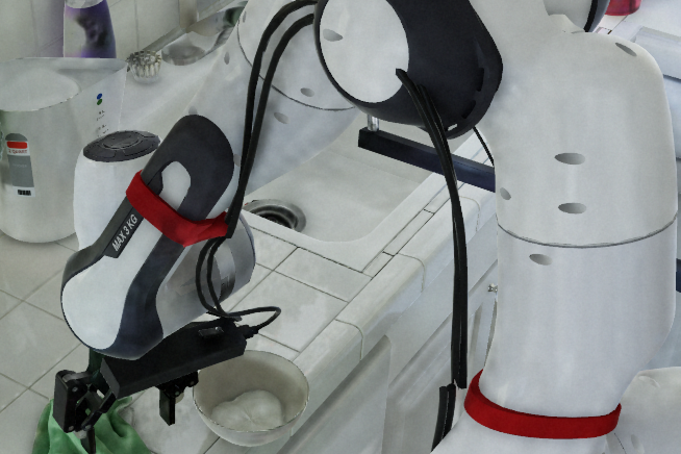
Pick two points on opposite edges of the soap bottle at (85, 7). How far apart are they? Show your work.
Actual span ≈ 6.2 cm
Opposite edges: (64, 7), (108, 7)
Span in the image = 108 - 64 = 44 px
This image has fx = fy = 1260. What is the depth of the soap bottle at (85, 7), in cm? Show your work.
Distance from the camera = focal length · actual span / span in the image = 1260 · 6.2 / 44 = 177.5 cm
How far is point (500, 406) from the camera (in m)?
0.80
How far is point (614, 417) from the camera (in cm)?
78.1
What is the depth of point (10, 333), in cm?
150.4
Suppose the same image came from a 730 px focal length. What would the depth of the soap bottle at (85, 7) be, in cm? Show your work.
Distance from the camera = focal length · actual span / span in the image = 730 · 6.2 / 44 = 102.9 cm
